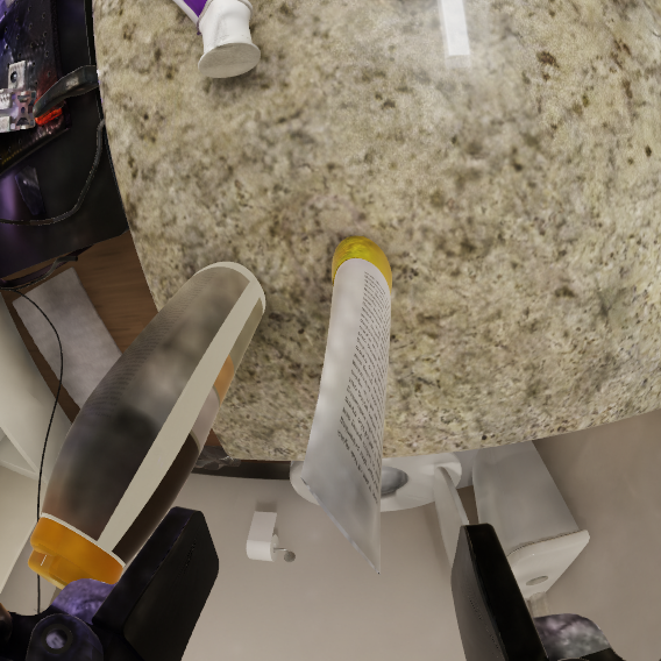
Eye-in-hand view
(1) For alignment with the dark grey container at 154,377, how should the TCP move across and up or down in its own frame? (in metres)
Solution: 0.073 meters to the left, 0.018 meters up.
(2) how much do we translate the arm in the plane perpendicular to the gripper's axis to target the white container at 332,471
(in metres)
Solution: 0.000 meters to the right, 0.015 meters up.
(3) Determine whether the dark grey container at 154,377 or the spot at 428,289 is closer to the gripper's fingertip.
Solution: The dark grey container at 154,377.
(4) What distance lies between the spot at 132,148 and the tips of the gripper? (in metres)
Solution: 0.233 meters.
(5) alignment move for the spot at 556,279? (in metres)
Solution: 0.132 meters to the right, 0.046 meters up.
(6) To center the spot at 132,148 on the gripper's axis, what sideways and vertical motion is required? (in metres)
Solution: 0.141 meters to the left, 0.132 meters up.
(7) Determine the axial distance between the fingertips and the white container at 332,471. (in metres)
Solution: 0.009 meters.
